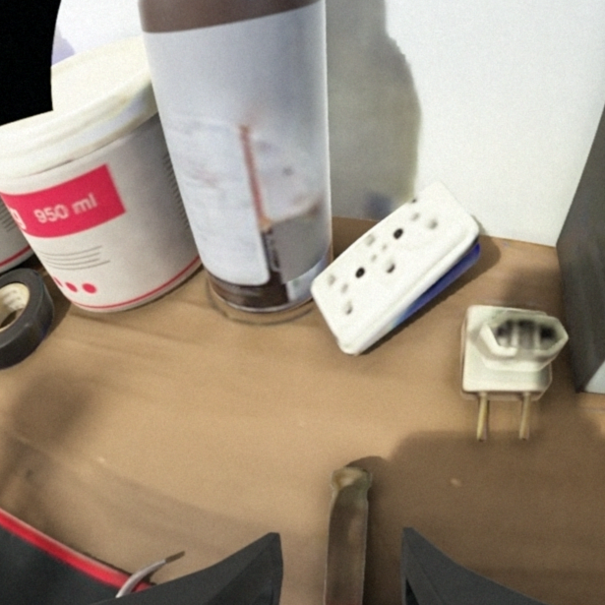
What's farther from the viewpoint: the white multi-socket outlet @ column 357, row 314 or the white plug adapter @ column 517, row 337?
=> Probably the white multi-socket outlet.
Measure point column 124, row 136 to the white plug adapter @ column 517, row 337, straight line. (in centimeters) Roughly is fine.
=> Around 17 cm.
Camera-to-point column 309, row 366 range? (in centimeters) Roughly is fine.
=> Roughly 19 cm from the viewpoint.
